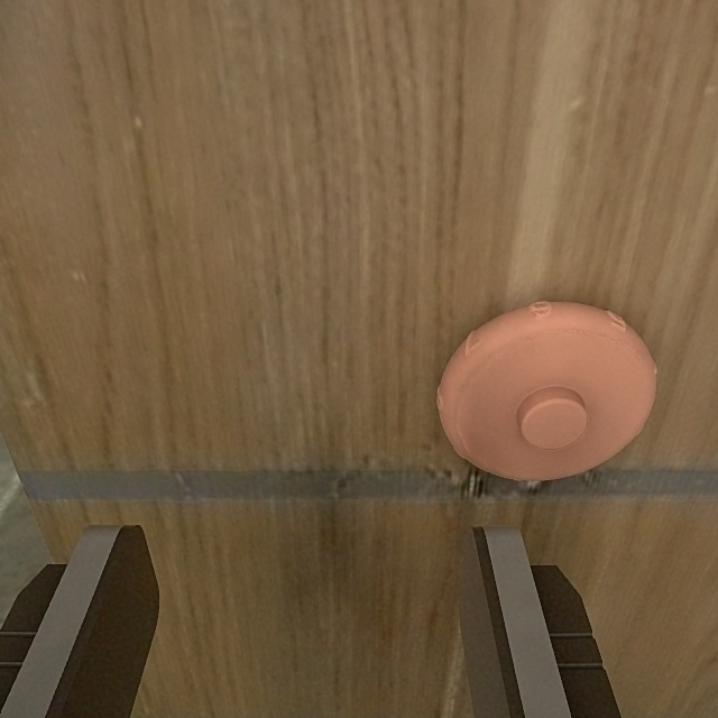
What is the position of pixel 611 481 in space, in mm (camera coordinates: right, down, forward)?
(118, 57, 311)

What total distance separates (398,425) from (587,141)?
0.447ft

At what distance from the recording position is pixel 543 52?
8.05 inches

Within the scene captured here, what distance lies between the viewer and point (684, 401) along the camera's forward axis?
11.14 inches

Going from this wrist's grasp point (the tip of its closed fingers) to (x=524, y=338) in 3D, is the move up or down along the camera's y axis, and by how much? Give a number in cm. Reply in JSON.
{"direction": "up", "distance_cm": 4.1}

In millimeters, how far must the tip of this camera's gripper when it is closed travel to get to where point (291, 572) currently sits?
264

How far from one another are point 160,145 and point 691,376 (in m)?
0.22

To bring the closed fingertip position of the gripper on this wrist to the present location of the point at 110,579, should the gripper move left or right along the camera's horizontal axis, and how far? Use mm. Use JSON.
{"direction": "left", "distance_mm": 24}

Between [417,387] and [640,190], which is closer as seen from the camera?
[640,190]

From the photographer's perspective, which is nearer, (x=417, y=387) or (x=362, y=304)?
(x=362, y=304)

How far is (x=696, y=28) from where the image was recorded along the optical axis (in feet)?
0.66

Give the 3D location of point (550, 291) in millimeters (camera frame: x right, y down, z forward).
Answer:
(72, -26, 253)

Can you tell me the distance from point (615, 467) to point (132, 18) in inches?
10.28

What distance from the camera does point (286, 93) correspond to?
0.695 feet

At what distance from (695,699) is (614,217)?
346 mm

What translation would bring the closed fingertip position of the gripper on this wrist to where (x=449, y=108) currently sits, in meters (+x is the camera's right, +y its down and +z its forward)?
(0.037, -0.114, 0.115)

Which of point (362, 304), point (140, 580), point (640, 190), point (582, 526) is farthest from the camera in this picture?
point (582, 526)

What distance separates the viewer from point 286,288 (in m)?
0.25

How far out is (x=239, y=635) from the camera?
0.38 meters

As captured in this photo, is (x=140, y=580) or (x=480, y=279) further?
(x=480, y=279)

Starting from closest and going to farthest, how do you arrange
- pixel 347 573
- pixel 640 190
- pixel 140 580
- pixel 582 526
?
pixel 140 580, pixel 640 190, pixel 582 526, pixel 347 573

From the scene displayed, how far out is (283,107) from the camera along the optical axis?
21.4 centimetres

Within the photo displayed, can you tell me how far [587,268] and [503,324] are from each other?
3.7cm

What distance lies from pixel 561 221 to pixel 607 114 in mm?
38

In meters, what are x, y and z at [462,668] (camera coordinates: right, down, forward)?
(0.062, 0.186, 0.402)

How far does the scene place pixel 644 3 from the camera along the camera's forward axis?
0.646 feet

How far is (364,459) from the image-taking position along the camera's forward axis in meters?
0.30
